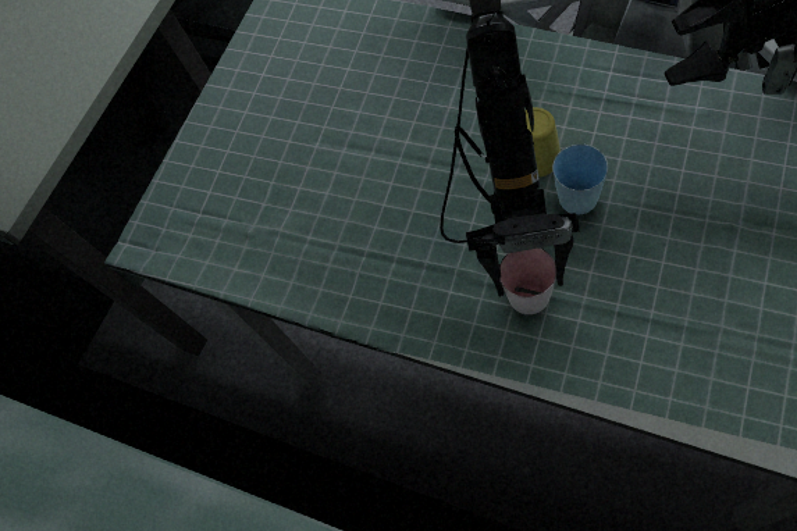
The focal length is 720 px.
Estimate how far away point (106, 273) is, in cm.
144.9
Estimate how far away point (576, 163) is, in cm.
104.1
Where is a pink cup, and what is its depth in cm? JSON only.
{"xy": [533, 266], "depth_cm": 99.8}
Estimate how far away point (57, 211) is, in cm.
205.0
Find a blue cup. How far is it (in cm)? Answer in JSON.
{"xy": [573, 163], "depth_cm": 104.0}
